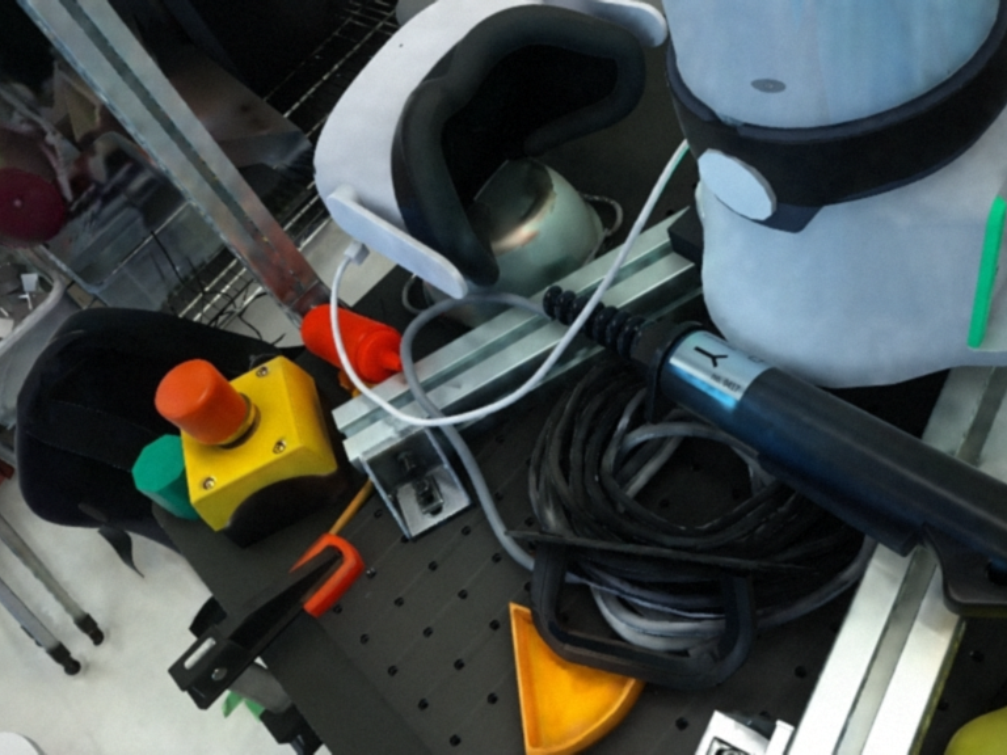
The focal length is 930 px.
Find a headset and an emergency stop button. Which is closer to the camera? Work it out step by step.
Headset: at (508, 100), depth ≈ 57.8 cm
Emergency stop button: at (286, 442), depth ≈ 51.6 cm
Compare the depths: 51.6 < 57.8
Closer: emergency stop button
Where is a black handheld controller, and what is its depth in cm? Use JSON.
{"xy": [926, 492], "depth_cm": 35.4}
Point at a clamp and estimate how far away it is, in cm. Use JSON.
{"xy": [324, 573], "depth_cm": 50.1}
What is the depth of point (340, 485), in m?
0.545
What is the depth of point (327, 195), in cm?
52.6
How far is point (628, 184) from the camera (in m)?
0.622
